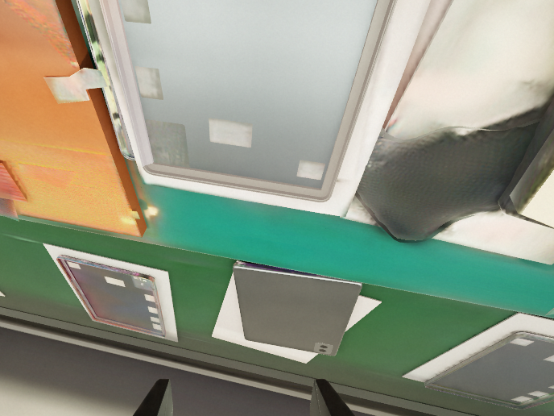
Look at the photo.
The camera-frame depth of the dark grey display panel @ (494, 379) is 59 centimetres.
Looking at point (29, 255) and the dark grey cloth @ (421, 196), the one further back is point (29, 255).
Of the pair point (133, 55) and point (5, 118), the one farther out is point (5, 118).
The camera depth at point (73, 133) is 27 centimetres.
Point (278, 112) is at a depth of 24 centimetres.
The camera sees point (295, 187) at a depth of 29 centimetres.
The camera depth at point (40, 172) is 31 centimetres.
